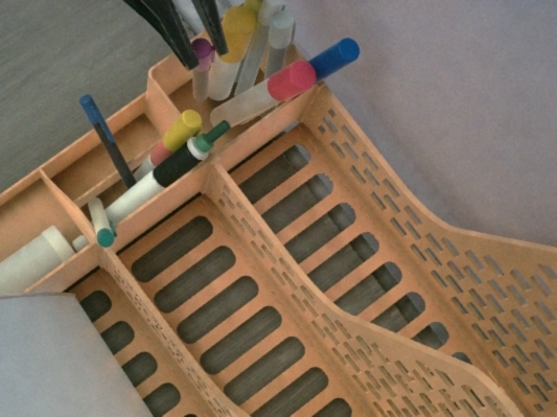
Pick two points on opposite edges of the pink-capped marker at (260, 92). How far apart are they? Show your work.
Actual span ≈ 1.6 cm
Edges: (256, 84), (268, 107)
Apparent span = √((268 - 256)² + (107 - 84)²) = 26 px
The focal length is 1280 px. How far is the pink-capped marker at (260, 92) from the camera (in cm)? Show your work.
Depth = focal length · actual span / apparent span = 1280 · 1.6 / 26 = 78.8 cm
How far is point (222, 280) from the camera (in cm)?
81.5
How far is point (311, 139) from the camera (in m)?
0.835
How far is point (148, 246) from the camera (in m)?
0.815
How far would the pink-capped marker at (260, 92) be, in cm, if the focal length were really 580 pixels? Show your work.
Depth = focal length · actual span / apparent span = 580 · 1.6 / 26 = 35.7 cm
